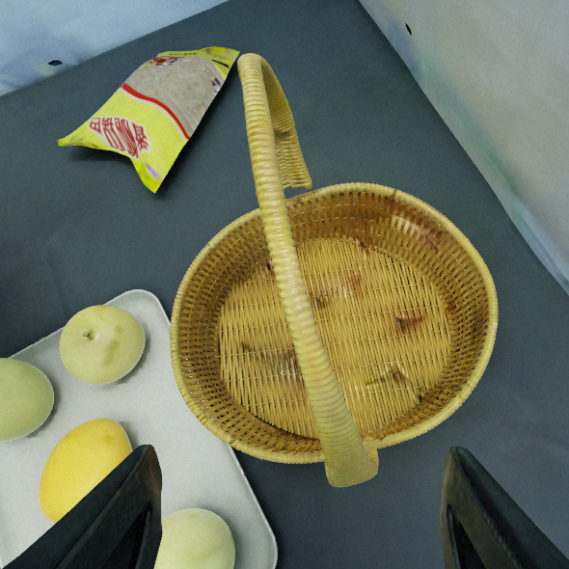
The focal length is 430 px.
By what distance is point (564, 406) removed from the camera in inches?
14.36

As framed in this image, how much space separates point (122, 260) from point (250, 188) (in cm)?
16.4

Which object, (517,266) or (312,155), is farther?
(312,155)

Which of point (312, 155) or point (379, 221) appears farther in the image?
point (312, 155)

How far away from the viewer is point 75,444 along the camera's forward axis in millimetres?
362

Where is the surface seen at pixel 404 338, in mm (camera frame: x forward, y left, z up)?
(410, -118, -52)

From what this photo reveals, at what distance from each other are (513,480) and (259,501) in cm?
22.1

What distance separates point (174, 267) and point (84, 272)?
103 millimetres

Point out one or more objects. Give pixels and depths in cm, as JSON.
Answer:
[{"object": "yellow-green pear", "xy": [84, 345], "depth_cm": 37.7}, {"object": "wicker handbasket", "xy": [326, 398], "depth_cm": 15.9}, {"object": "yellow snack bag", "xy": [143, 126], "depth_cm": 49.0}]

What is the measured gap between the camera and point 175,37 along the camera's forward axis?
0.602 metres

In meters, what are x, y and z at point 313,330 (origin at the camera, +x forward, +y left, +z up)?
(0.152, -0.011, -0.016)

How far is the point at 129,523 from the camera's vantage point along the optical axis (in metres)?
0.089

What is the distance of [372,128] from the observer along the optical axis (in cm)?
50.0

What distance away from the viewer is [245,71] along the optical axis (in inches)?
7.27

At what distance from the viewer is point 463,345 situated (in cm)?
35.9

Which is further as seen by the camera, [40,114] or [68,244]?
[40,114]

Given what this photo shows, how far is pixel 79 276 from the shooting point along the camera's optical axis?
1.619ft

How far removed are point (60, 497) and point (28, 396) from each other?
0.326ft
